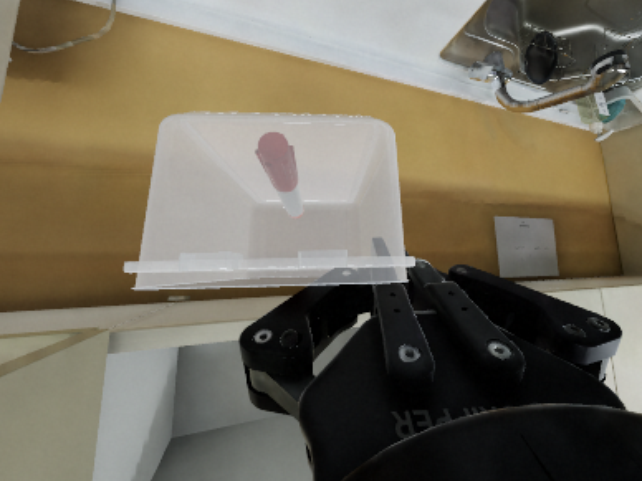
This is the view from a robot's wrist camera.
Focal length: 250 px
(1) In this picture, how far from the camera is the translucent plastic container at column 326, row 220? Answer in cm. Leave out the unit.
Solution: 10.1
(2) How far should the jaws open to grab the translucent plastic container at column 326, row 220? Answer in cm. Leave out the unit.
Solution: 10.3
